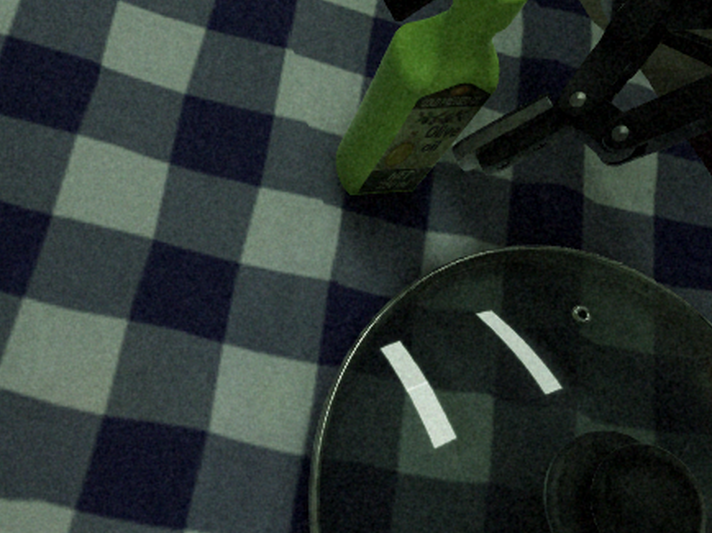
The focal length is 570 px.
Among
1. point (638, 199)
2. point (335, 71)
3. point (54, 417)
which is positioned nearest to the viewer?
point (54, 417)

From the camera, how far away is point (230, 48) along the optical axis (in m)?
0.302

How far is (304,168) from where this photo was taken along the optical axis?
289 mm

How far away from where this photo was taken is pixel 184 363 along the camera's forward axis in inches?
9.26

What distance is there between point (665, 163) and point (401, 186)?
6.67 inches

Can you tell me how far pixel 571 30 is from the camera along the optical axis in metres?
0.379

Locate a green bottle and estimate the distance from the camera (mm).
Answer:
(442, 69), 216 mm

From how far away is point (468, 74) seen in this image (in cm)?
22.0

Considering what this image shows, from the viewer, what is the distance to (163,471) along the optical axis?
0.216 m

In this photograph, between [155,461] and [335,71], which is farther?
[335,71]

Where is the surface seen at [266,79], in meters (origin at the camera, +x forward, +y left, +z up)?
(0.302, 0.048, 0.093)

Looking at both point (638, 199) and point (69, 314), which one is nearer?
point (69, 314)

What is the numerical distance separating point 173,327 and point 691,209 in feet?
0.973

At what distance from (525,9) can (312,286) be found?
224 mm

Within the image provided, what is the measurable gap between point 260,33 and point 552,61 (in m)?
0.171

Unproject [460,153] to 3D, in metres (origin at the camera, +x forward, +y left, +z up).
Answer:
(0.229, -0.037, 0.041)

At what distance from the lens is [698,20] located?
0.217 m

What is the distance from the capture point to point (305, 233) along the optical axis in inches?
10.86
